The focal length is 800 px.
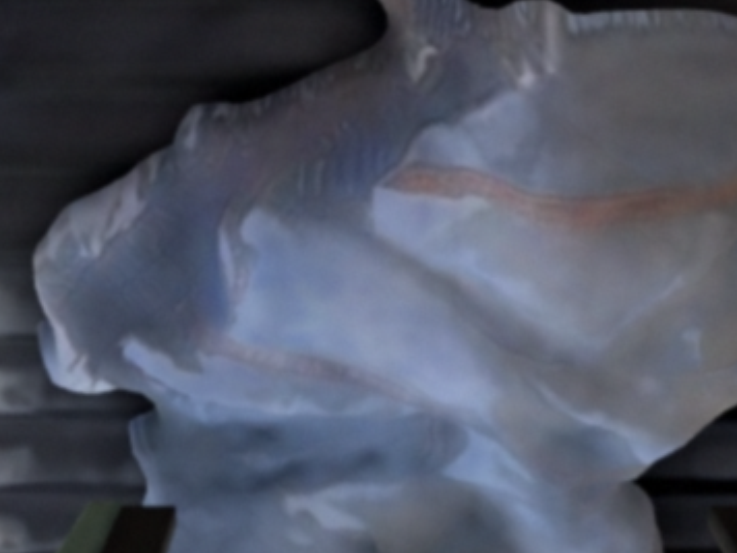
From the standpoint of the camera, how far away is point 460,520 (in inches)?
6.95

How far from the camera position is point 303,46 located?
17.6 centimetres

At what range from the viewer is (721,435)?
202mm

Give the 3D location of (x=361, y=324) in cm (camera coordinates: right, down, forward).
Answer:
(-0.2, 1.0, 16.8)

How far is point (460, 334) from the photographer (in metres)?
0.17

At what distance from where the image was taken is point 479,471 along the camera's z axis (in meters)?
0.17

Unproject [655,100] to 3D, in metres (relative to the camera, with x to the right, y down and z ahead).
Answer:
(0.048, -0.030, 0.136)

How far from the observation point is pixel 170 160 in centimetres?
17.5

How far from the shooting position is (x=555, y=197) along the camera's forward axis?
143 mm

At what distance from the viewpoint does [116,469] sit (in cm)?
20.1
